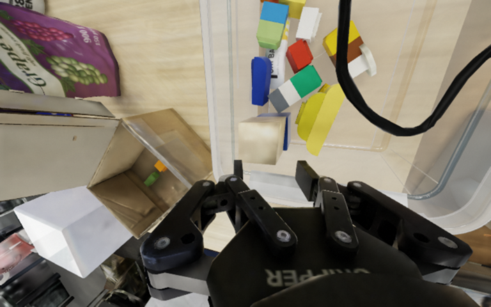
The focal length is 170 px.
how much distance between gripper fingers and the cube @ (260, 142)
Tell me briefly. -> The cube @ (260, 142) is 0.051 m away.
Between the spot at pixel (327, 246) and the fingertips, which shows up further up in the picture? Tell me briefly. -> The fingertips are further up in the picture.
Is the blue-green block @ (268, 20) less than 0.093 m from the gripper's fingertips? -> No.
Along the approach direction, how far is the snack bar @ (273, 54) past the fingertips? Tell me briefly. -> Still 0.132 m.
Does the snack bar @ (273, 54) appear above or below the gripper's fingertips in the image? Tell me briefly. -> The snack bar @ (273, 54) appears above the gripper's fingertips in the image.
